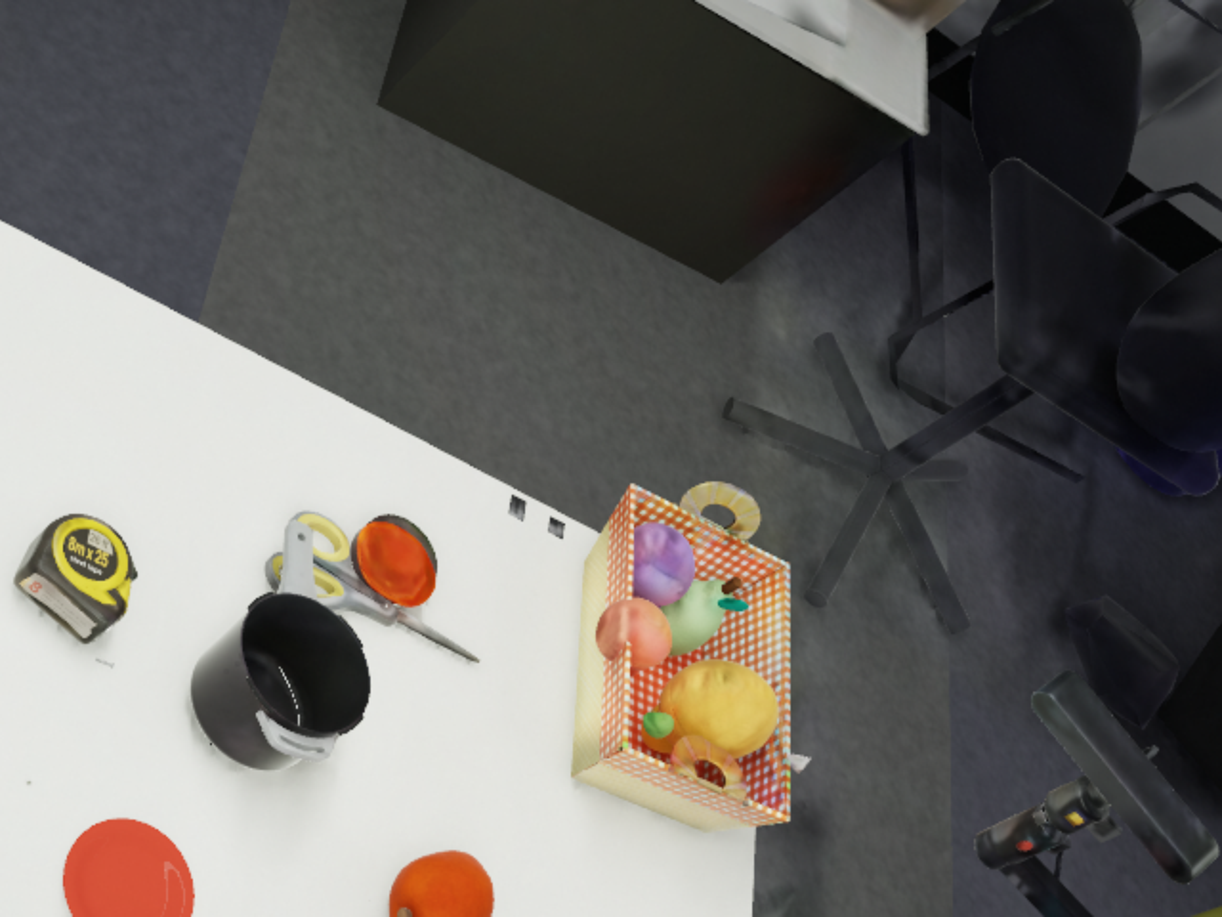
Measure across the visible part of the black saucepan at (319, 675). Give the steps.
Actual span ~ 11.8 cm
Endpoints: (235, 620), (366, 706)
Span in the image = sqrt((366 - 235)**2 + (706 - 620)**2) = 157 px
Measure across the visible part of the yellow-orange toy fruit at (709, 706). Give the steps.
Actual span ~ 10.2 cm
Endpoints: (658, 703), (778, 712)
Span in the image = sqrt((778 - 658)**2 + (712 - 703)**2) = 120 px
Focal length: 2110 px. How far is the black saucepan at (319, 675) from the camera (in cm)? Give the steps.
Distance = focal length * actual span / span in the image = 2110 * 11.8 / 157 = 158.6 cm
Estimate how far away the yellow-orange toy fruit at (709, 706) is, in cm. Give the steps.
Distance = focal length * actual span / span in the image = 2110 * 10.2 / 120 = 179.3 cm
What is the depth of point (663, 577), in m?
1.80
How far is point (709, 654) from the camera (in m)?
1.92
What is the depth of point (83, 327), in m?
1.66
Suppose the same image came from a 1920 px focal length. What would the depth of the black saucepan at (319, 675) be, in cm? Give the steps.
Distance = focal length * actual span / span in the image = 1920 * 11.8 / 157 = 144.3 cm
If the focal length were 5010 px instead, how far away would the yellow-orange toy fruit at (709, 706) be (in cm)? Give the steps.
Distance = focal length * actual span / span in the image = 5010 * 10.2 / 120 = 425.9 cm
